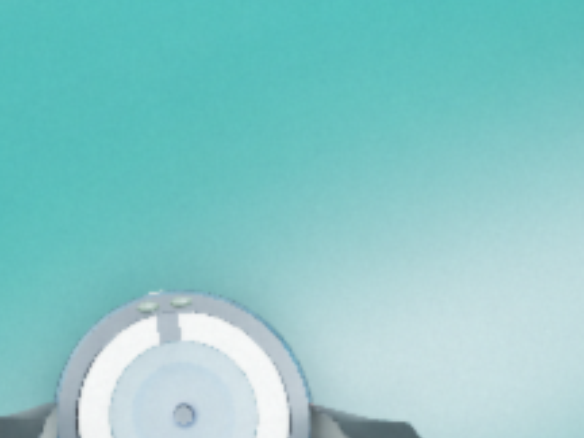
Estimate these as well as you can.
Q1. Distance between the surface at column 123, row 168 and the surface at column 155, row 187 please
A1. 0.008m.

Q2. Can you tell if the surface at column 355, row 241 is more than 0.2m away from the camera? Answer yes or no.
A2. Yes.

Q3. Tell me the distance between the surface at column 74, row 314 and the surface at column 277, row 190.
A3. 0.051m.

